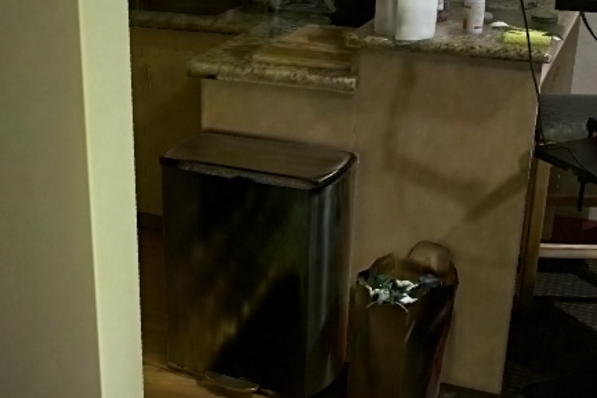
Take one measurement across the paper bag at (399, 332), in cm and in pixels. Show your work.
Actual span ≈ 24.8 cm
Edge pixels: (352, 324), (446, 341)
Apparent span = sqrt((446 - 352)^2 + (341 - 324)^2) = 96 px
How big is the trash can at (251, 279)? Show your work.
Actual span ≈ 69.4 cm
Edge pixels: (244, 392), (260, 139)
Apparent span = sqrt((260 - 244)^2 + (392 - 139)^2) = 254 px
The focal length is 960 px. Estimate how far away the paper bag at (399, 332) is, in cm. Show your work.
Depth = focal length * actual span / apparent span = 960 * 24.8 / 96 = 248.0 cm
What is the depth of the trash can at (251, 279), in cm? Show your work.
Depth = focal length * actual span / apparent span = 960 * 69.4 / 254 = 262.3 cm
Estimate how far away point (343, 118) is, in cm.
256.8
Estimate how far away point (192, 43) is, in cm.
332.6
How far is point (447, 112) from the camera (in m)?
2.449
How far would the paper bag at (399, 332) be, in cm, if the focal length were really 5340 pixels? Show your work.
Depth = focal length * actual span / apparent span = 5340 * 24.8 / 96 = 1379.5 cm
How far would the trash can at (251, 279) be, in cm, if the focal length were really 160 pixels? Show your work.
Depth = focal length * actual span / apparent span = 160 * 69.4 / 254 = 43.7 cm
